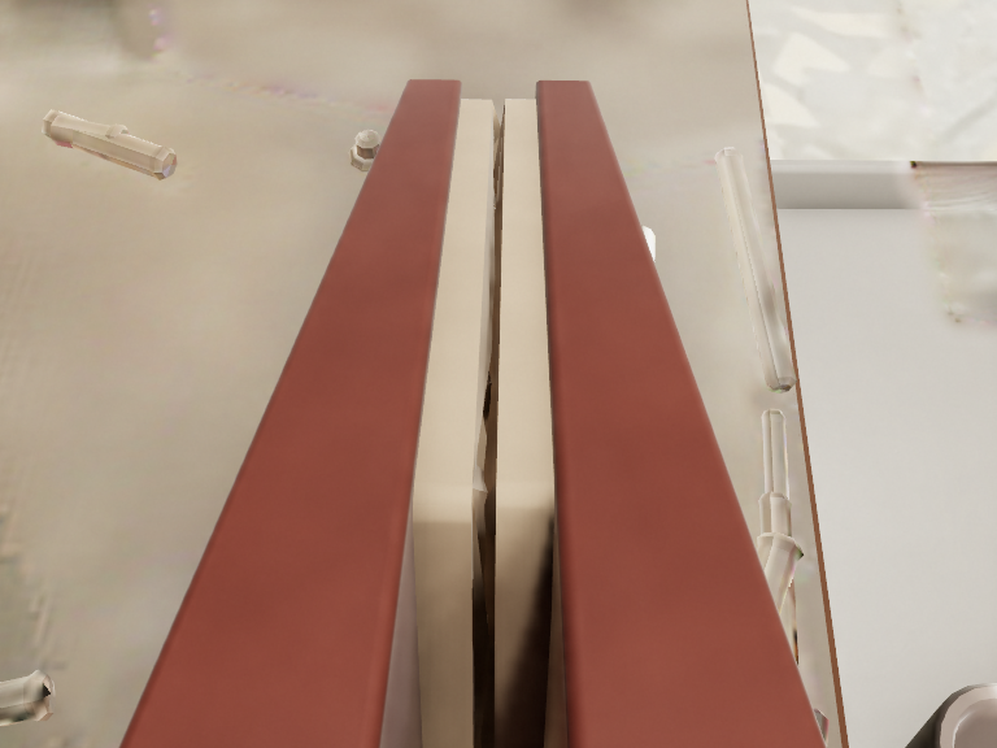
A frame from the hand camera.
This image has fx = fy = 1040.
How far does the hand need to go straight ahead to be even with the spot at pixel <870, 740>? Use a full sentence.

In the gripper's forward direction, the gap from the tips to the spot at pixel <870, 740> measures 84 millimetres.

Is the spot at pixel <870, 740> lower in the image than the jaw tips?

Yes.

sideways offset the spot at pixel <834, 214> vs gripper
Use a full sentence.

Centering the tool tip on the spot at pixel <834, 214> calls for a sideways translation of 99 millimetres to the right.

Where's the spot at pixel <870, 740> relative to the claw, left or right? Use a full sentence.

With the gripper as reference, the spot at pixel <870, 740> sits to the right.

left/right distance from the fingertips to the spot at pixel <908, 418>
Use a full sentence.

The lateral shift required before the jaws line up with the spot at pixel <908, 418> is 108 millimetres to the right.

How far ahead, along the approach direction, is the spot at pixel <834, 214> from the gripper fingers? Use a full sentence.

Projected onto the approach axis, the distance from the fingertips to the spot at pixel <834, 214> comes to 224 millimetres.

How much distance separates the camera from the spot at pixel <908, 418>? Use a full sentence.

In camera coordinates, the spot at pixel <908, 418> has a depth of 279 millimetres.

